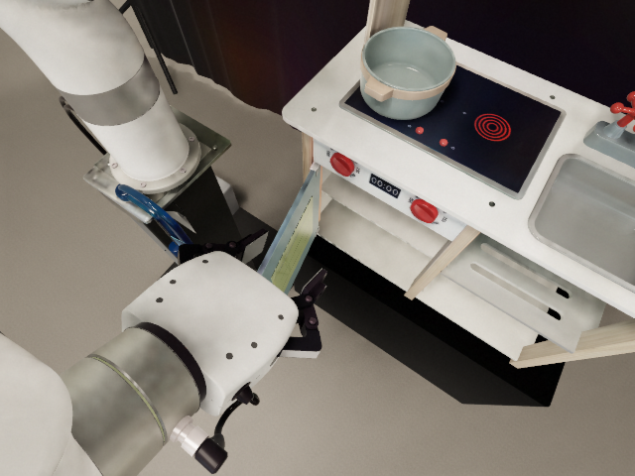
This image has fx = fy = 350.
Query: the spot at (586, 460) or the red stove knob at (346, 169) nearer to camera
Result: The red stove knob at (346, 169)
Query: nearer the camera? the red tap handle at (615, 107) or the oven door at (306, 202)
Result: The red tap handle
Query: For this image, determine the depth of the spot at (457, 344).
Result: 28.3 inches
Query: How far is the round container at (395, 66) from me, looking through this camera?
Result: 20.5 inches
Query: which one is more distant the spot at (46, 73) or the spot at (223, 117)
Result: The spot at (223, 117)
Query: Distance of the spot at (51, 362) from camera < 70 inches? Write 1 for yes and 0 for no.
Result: 1
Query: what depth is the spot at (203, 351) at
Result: 9.1 inches
